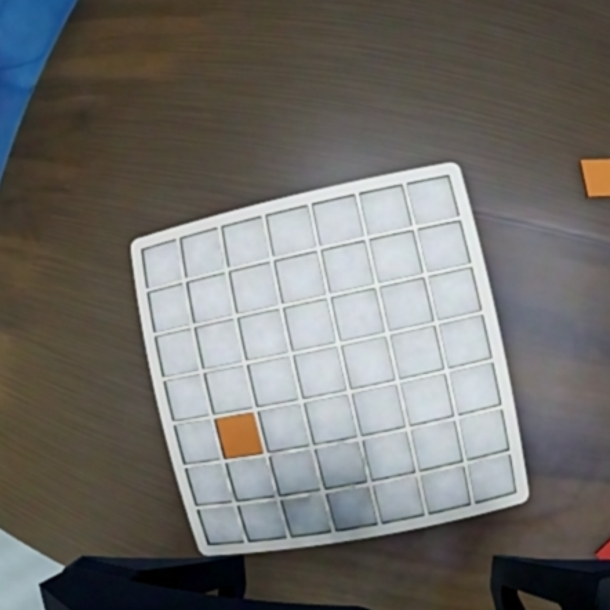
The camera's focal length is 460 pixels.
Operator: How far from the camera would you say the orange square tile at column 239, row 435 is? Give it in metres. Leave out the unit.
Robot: 0.276
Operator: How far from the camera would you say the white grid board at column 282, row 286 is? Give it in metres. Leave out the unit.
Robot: 0.279
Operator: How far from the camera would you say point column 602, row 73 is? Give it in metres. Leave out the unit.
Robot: 0.253
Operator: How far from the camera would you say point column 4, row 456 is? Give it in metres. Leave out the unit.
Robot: 0.321
